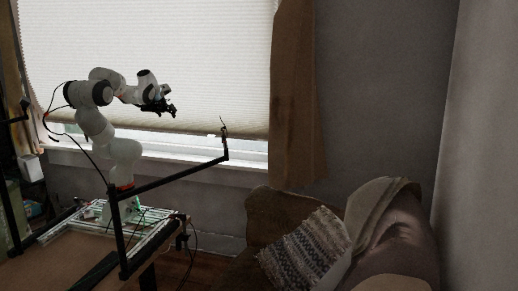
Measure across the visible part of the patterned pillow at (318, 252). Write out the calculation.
Actual span ≈ 43.4 cm
Edges: (274, 286), (347, 232)
Apparent span = √((347 − 274)² + (286 − 232)²) = 91 px
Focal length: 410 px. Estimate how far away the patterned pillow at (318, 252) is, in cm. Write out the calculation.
Depth = focal length × actual span ÷ apparent span = 410 × 43.4 ÷ 91 = 195.5 cm
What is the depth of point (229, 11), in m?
2.273
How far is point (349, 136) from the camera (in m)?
2.429
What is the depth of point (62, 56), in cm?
267.4
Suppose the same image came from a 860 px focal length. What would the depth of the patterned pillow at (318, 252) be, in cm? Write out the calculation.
Depth = focal length × actual span ÷ apparent span = 860 × 43.4 ÷ 91 = 410.2 cm
